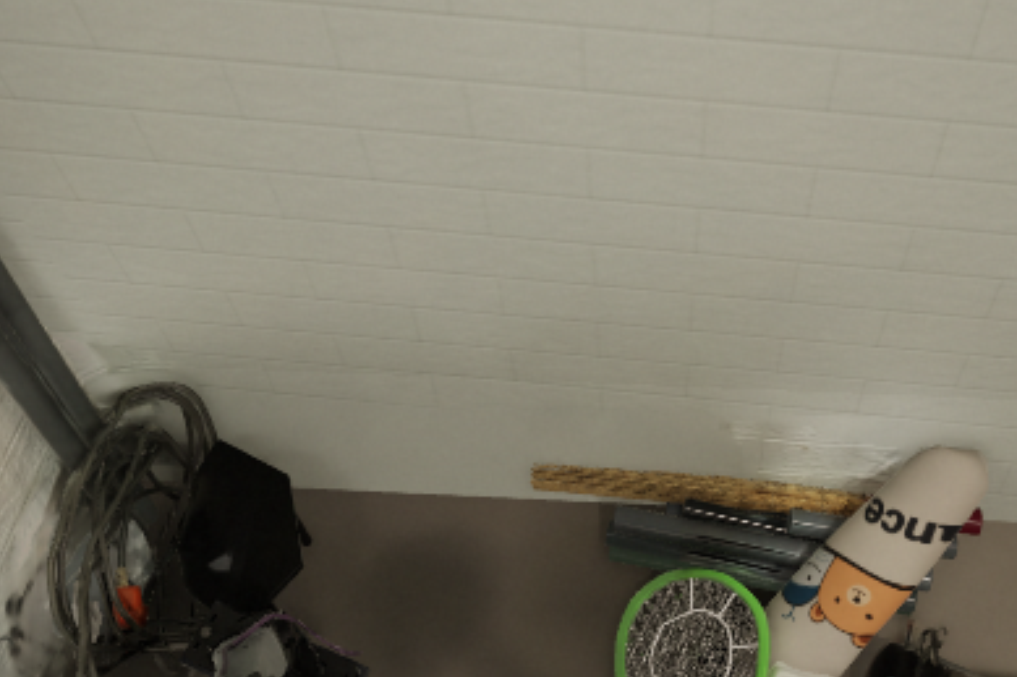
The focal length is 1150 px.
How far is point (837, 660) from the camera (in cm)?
145.9
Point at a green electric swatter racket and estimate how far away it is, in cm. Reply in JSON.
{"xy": [623, 649], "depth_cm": 155.4}
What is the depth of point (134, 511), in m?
1.648
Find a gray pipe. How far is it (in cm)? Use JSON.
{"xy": [691, 537], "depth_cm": 158.3}
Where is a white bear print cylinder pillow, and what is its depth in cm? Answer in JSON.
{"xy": [892, 563], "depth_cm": 146.2}
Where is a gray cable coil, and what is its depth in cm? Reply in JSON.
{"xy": [121, 602], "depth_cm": 144.5}
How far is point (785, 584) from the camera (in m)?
1.540
